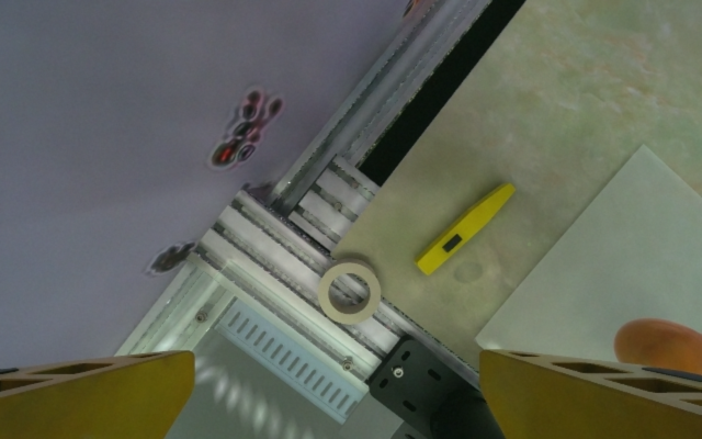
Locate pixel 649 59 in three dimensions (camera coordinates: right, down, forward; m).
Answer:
(0.307, -0.164, 0.234)

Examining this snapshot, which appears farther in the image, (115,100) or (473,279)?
(473,279)

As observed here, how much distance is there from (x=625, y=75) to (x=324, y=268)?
368 mm

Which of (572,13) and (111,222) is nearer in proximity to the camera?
(111,222)

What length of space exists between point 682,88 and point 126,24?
454 millimetres

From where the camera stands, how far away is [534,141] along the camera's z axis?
23.4cm

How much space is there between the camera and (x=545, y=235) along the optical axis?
237 millimetres

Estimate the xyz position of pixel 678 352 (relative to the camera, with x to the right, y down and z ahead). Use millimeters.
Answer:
(262, 107, 183)

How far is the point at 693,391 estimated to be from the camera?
39 mm

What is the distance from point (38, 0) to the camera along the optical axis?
6.2cm

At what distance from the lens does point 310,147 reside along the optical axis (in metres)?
0.28

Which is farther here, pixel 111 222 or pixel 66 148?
pixel 111 222

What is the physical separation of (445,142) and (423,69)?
11.2 centimetres

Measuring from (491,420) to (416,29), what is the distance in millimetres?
423

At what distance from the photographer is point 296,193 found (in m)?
0.28

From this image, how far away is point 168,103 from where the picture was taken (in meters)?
0.11

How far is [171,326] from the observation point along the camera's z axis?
234 millimetres

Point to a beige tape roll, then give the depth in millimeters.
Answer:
(365, 306), 217 millimeters
